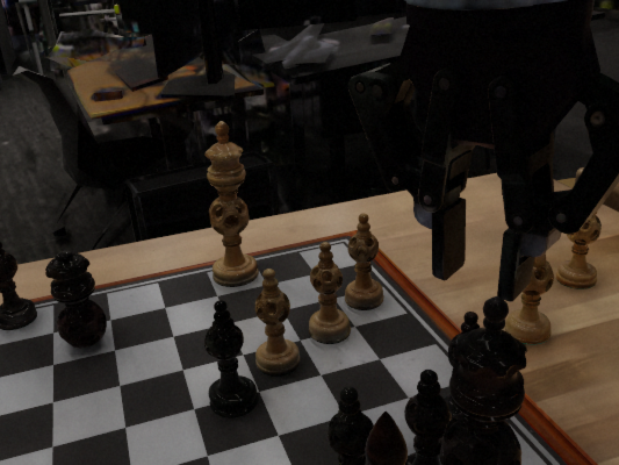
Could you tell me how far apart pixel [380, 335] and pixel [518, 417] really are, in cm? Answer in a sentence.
The segment joining pixel [380, 335] and pixel [518, 417] has a length of 10.7 centimeters.
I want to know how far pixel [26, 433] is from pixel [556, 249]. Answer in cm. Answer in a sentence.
Between pixel [26, 433] and pixel [556, 249], the distance is 43.8 centimeters.
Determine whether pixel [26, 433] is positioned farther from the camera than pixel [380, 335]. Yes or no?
No.
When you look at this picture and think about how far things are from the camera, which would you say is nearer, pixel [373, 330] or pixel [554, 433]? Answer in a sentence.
Of the two, pixel [373, 330] and pixel [554, 433], the one nearest the camera is pixel [554, 433].
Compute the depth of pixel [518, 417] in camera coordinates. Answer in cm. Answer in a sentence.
In this image, the depth of pixel [518, 417] is roughly 35.4 centimeters.
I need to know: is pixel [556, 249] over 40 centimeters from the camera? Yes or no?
Yes.
